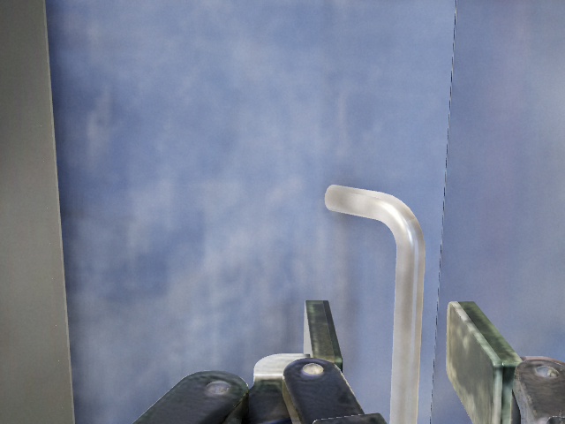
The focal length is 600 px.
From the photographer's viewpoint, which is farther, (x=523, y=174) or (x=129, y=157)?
(x=523, y=174)

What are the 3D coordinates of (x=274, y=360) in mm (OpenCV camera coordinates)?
(-2, 34, 136)

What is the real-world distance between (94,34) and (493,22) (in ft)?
0.559

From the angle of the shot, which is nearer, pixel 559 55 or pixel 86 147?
pixel 86 147

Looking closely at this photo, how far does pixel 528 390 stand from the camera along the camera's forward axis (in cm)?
11.3

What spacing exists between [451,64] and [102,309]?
0.152m

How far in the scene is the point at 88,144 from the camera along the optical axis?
0.405 ft

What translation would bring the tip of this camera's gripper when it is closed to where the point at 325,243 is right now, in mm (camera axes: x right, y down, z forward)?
(-16, -24, 15)

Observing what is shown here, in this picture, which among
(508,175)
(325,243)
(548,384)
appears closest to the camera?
(548,384)

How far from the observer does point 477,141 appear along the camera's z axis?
0.786ft

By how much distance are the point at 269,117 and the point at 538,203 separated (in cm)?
18.7

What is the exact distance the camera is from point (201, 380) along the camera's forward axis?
116 millimetres

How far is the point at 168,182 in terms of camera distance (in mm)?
139

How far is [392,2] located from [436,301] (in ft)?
0.375

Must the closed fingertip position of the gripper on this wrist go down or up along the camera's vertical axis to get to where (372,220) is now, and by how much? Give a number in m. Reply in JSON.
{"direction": "up", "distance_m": 0.031}

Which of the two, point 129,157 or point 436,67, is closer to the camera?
point 129,157

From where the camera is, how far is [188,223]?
14.4cm

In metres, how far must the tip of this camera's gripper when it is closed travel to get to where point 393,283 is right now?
0.047

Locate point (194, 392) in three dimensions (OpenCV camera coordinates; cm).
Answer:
(-1.6, 3.4, 11.2)

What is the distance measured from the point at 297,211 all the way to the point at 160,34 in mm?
63

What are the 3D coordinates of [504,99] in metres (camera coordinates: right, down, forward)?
(0.093, -0.047, 0.251)

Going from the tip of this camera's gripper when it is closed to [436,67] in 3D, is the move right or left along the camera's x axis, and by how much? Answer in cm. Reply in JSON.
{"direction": "right", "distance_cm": 2.5}

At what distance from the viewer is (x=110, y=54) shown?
124 mm

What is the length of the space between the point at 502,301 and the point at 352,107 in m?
0.147

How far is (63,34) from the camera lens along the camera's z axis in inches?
4.58

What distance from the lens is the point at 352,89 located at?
180 millimetres

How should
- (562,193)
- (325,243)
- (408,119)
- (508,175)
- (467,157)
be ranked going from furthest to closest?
(562,193)
(508,175)
(467,157)
(408,119)
(325,243)
